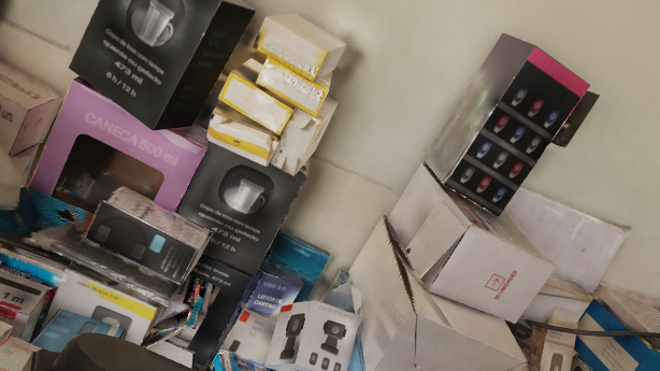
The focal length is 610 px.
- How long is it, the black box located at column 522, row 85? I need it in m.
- 0.203 metres
